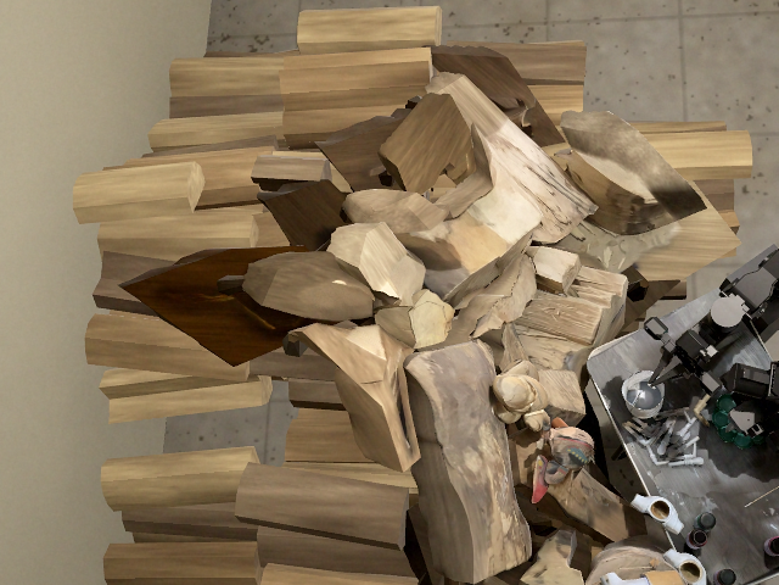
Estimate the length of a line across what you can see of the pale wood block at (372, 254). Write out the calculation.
True size: about 22.0 cm
Edge pixels: (349, 225), (413, 305)
Apparent size = sqrt((413 - 349)^2 + (305 - 225)^2) = 102 px
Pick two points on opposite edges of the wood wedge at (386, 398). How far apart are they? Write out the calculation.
True size: about 30.4 cm
Edge pixels: (343, 327), (421, 456)
Apparent size = sqrt((421 - 343)^2 + (456 - 327)^2) = 151 px
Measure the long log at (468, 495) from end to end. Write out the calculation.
True size: about 46.3 cm
Edge pixels: (438, 348), (486, 578)
Apparent size = sqrt((486 - 438)^2 + (578 - 348)^2) = 235 px
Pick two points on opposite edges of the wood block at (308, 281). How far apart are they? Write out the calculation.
True size: about 13.9 cm
Edge pixels: (308, 252), (308, 318)
Apparent size = 318 - 252 = 66 px
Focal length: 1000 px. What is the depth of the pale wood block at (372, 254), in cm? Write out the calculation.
Distance = focal length * true size / apparent size = 1000 * 22.0 / 102 = 215.7 cm
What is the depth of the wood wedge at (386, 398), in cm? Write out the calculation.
Distance = focal length * true size / apparent size = 1000 * 30.4 / 151 = 201.3 cm
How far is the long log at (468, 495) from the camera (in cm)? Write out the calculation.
Distance = focal length * true size / apparent size = 1000 * 46.3 / 235 = 197.0 cm
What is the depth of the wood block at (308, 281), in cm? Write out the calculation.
Distance = focal length * true size / apparent size = 1000 * 13.9 / 66 = 210.6 cm
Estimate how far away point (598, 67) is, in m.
3.226
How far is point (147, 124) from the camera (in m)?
2.954
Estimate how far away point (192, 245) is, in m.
2.373
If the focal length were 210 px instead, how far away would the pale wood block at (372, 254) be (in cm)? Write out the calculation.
Distance = focal length * true size / apparent size = 210 * 22.0 / 102 = 45.3 cm
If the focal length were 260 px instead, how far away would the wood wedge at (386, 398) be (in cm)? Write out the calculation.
Distance = focal length * true size / apparent size = 260 * 30.4 / 151 = 52.3 cm
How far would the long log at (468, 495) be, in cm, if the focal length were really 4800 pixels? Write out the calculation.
Distance = focal length * true size / apparent size = 4800 * 46.3 / 235 = 945.7 cm
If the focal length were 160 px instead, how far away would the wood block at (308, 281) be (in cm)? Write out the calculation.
Distance = focal length * true size / apparent size = 160 * 13.9 / 66 = 33.7 cm
